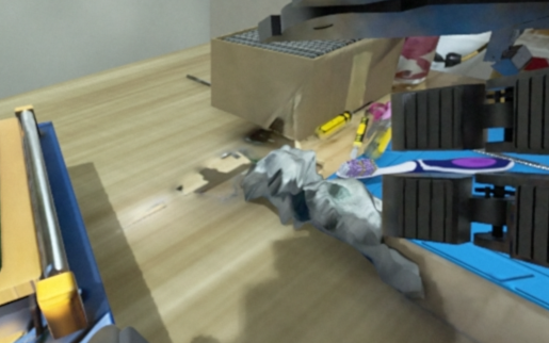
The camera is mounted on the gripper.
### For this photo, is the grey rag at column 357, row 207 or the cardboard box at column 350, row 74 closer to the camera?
the grey rag

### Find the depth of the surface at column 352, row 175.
Roughly 0.382 m from the viewpoint.

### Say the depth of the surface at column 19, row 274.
Depth: 0.132 m.

